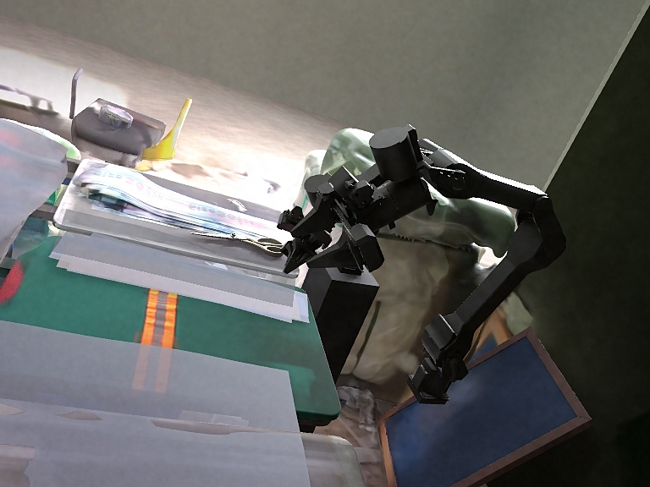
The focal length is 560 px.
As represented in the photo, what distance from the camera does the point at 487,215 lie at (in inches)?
74.96

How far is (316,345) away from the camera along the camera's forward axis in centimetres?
112.3

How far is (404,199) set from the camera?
82.3 cm

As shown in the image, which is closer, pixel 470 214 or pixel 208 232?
pixel 208 232

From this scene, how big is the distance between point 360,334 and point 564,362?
29.84 inches

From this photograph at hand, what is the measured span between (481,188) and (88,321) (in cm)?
67.6

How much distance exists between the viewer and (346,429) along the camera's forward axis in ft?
6.946

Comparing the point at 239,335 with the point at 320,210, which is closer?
the point at 320,210

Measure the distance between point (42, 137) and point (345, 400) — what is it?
1.465m

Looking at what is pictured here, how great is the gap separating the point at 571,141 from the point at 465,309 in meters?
1.466

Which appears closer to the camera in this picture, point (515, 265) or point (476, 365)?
point (515, 265)

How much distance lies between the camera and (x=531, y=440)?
169.7 centimetres

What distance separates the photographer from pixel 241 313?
1125 millimetres

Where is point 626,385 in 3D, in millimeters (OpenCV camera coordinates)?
(893, 420, 1658)

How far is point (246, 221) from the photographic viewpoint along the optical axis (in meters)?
1.505

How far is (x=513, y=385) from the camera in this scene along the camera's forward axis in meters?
1.891

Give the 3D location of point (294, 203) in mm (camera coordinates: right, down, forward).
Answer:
(-131, -175, 2447)
